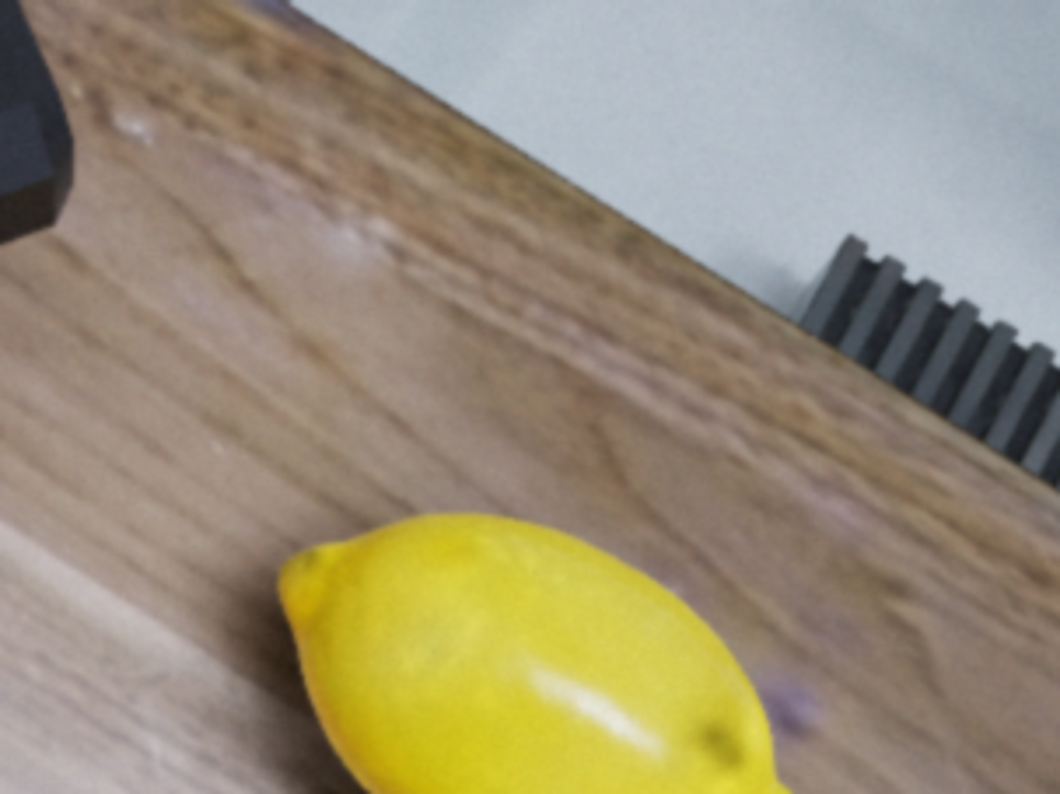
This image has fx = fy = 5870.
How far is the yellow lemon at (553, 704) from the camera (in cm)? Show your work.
Physical size ≈ 6.8 cm
Endpoints: (346, 766), (730, 652)
Apparent size = √((730 − 346)² + (766 − 652)²) = 401 px
Distance from the camera = focal length × physical size / apparent size = 5870 × 6.8 / 401 = 99.5 cm
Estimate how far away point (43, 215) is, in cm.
92.5
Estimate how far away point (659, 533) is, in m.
1.047
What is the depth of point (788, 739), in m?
1.043
